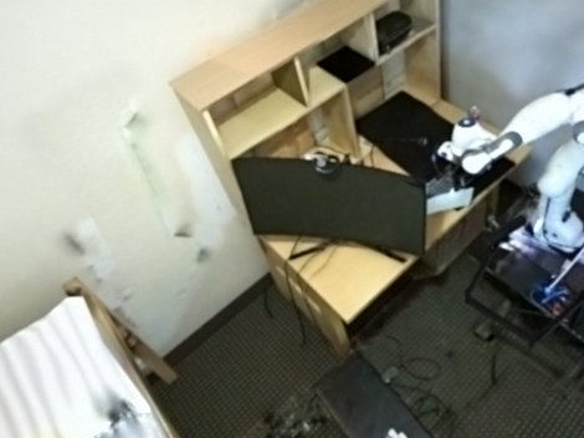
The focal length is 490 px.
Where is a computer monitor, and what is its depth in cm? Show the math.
Position in the image: (342, 207)
Edges: (243, 203), (427, 209)
Size in the image = √((427 - 243)² + (209 - 203)²) = 184 px
True size ≈ 72.5 cm
Depth = focal length · true size / size in the image = 490 · 72.5 / 184 = 193.1 cm
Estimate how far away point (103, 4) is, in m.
1.586
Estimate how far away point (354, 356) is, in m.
2.123
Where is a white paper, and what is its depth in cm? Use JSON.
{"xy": [456, 202], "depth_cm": 211.1}
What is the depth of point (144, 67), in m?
1.778
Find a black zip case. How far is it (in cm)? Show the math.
Position in the image: (388, 25)
Edges: (392, 11), (397, 45)
Size in the image = √((397 - 392)² + (45 - 11)²) = 34 px
True size ≈ 16.2 cm
Depth = focal length · true size / size in the image = 490 · 16.2 / 34 = 233.5 cm
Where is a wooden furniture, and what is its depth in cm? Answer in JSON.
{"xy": [465, 229], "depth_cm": 280.1}
